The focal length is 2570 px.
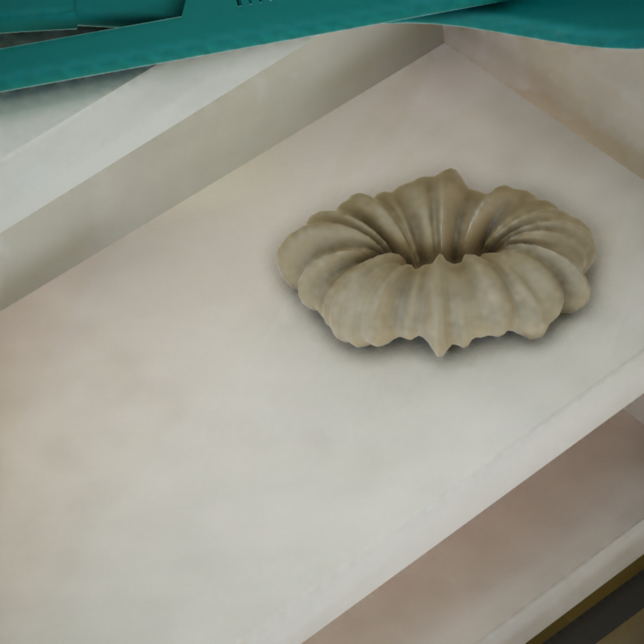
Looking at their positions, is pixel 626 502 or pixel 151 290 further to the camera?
pixel 626 502

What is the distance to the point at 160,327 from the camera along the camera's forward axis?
62.3 centimetres

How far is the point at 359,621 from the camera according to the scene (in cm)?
67.0

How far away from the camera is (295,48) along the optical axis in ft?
1.494

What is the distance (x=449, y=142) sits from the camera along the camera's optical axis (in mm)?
660

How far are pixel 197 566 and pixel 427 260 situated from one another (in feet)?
0.323

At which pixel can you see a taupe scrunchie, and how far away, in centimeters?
(455, 261), 61.6 centimeters

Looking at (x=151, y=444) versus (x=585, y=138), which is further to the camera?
(x=585, y=138)

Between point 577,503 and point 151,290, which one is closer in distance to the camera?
point 151,290

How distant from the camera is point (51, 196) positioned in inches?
17.08

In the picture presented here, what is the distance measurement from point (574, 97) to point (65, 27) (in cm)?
24.0

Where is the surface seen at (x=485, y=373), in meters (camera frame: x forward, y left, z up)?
(0.602, -0.038, -0.012)

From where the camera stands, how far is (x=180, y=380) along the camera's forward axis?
2.002ft

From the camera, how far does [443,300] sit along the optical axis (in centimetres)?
59.2

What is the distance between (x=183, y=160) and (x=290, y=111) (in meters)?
0.034

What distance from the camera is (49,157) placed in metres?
0.429

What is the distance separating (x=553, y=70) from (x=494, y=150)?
0.025m

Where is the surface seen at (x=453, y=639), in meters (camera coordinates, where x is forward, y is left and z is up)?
(0.663, -0.034, -0.082)
